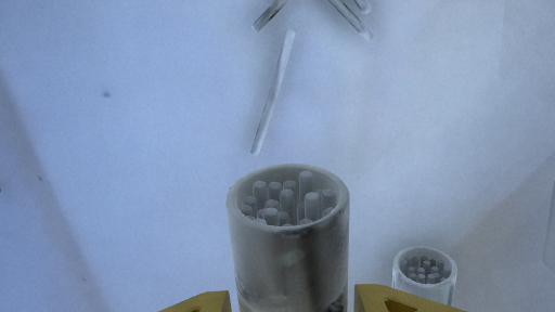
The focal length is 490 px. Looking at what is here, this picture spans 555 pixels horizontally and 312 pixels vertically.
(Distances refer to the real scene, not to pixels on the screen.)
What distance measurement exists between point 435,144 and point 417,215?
0.027 m

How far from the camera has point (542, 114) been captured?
15.3 centimetres

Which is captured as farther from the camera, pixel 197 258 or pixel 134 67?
pixel 197 258

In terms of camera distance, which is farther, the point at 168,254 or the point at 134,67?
the point at 168,254

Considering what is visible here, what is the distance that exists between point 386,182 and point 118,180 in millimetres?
83

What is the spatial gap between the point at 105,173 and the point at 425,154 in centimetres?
9.8

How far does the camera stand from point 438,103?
0.146 m

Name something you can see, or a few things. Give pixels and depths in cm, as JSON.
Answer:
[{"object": "cylindrical tube", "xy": [279, 242], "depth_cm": 7.2}, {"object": "grey pin", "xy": [268, 17], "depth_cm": 12.3}]

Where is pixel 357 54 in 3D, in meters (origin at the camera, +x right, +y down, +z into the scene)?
(0.022, -0.028, 0.135)

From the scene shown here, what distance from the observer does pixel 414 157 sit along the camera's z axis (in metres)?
0.154

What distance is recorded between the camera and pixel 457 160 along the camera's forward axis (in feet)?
0.515

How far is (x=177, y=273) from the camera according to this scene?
0.162 meters

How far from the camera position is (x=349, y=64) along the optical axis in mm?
136

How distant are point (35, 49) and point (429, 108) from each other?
0.110m

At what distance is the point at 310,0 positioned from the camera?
0.412ft

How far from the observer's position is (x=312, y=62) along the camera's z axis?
13.4 cm

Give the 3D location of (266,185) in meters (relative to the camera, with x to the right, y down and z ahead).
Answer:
(-0.002, 0.005, 0.085)
